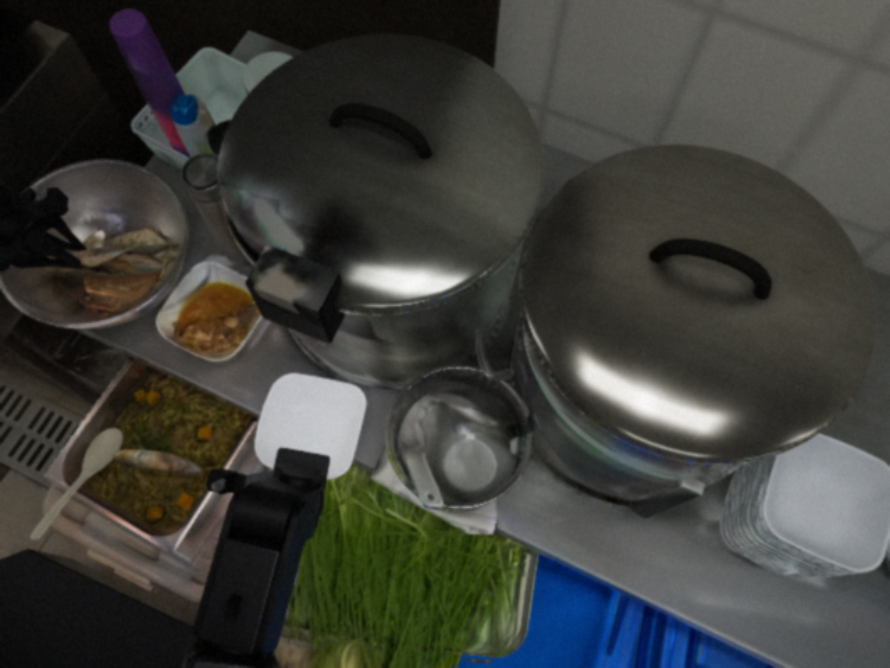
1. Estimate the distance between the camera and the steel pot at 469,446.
It's 104.5 centimetres away.
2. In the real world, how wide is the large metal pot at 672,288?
Somewhere near 42.6 centimetres.
